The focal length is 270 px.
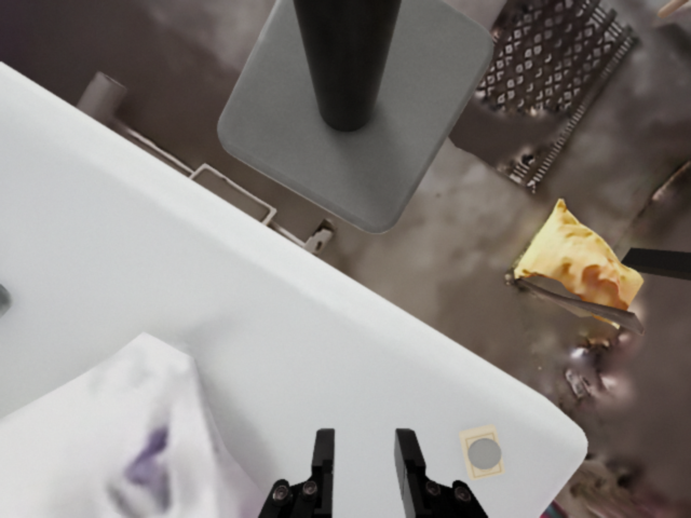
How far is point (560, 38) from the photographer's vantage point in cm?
83.4

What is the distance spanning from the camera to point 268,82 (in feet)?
1.988

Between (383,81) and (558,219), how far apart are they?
2.372 ft

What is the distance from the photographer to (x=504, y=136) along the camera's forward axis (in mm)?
872

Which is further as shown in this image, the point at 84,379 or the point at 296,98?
the point at 296,98

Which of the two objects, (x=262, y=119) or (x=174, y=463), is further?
(x=262, y=119)

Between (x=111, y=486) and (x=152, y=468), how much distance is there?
24 millimetres

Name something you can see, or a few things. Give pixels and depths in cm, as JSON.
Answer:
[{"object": "beige rectangular slip", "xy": [475, 472], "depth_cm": 19.4}]

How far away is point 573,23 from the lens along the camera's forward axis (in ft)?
2.719

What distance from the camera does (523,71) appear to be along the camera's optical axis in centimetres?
84.5

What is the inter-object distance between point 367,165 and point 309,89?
8.30 inches

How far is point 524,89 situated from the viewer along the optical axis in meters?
0.853

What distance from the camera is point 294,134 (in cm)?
62.0

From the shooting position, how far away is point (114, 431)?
0.166 m

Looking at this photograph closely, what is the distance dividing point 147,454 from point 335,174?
569mm

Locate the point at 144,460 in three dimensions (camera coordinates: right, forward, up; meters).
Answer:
(-0.124, 0.168, -0.124)

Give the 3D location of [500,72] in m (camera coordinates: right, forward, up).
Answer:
(0.480, 0.845, 0.577)

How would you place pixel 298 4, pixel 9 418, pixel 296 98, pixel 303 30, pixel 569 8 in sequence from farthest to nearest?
pixel 569 8
pixel 296 98
pixel 303 30
pixel 298 4
pixel 9 418
